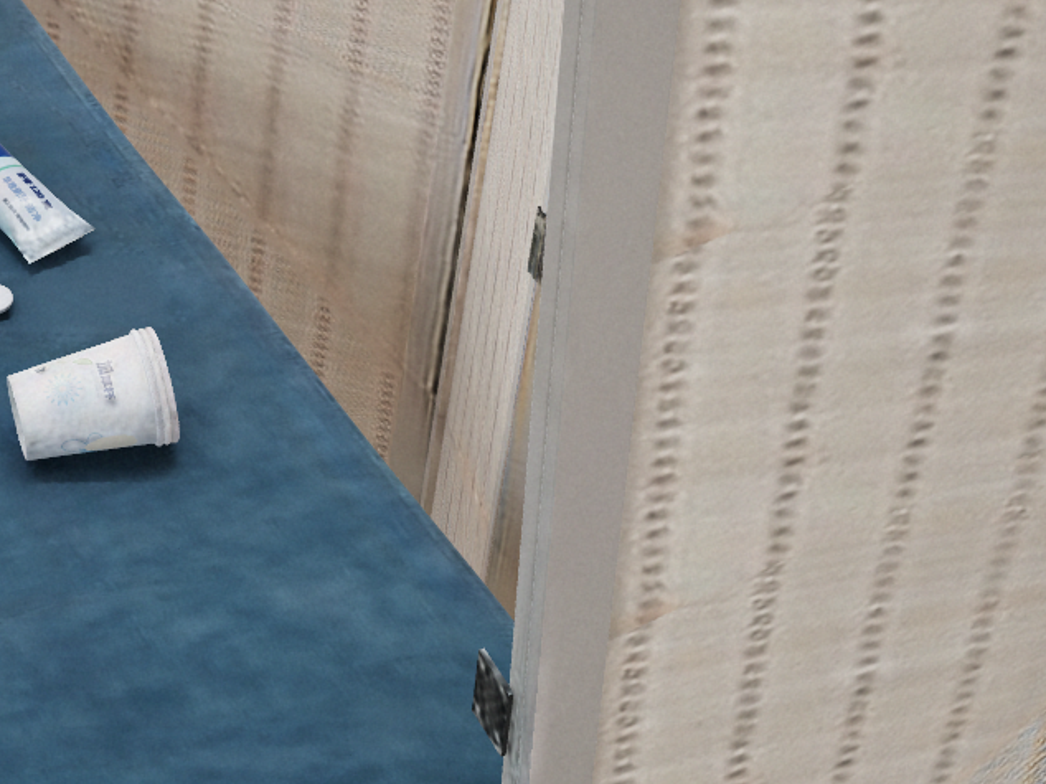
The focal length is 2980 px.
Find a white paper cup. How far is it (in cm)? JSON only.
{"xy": [117, 395], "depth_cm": 176.0}
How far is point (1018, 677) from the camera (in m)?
1.585
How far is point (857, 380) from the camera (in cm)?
137.8
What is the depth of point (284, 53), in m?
2.349
